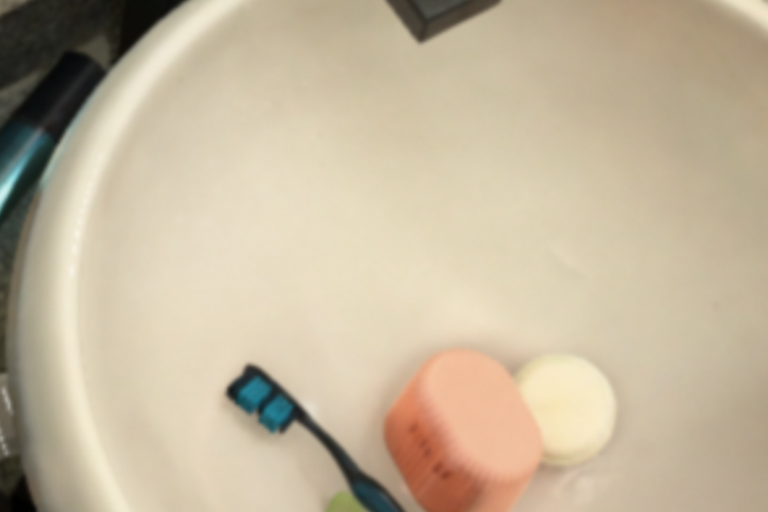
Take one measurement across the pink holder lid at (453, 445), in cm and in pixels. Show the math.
Real span: about 5.9 cm
Edge pixels: (401, 475), (527, 404)
Span in pixels = sqrt((527 - 401)^2 + (475 - 404)^2) = 145 px
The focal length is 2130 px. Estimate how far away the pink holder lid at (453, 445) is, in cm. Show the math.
Distance from the camera = focal length * real span / span in pixels = 2130 * 5.9 / 145 = 86.7 cm
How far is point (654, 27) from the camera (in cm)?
89.2
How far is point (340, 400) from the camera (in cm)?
88.7
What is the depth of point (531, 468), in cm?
84.7
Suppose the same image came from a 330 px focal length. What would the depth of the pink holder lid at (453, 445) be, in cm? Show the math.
Distance from the camera = focal length * real span / span in pixels = 330 * 5.9 / 145 = 13.4 cm
